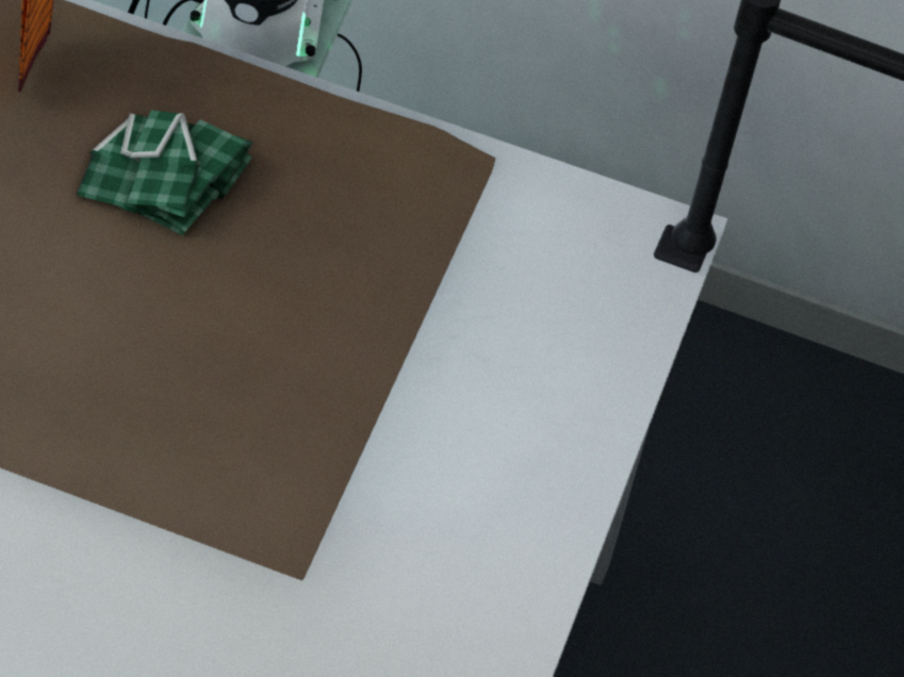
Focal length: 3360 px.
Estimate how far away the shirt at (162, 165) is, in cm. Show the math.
Physical span ≈ 18.9 cm
Opposite edges: (100, 142), (228, 191)
Apparent span = √((228 − 100)² + (191 − 142)²) = 137 px
Distance = focal length × physical span / apparent span = 3360 × 18.9 / 137 = 463.5 cm
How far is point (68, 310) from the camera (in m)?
4.33
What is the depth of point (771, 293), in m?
5.40
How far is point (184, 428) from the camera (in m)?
4.22
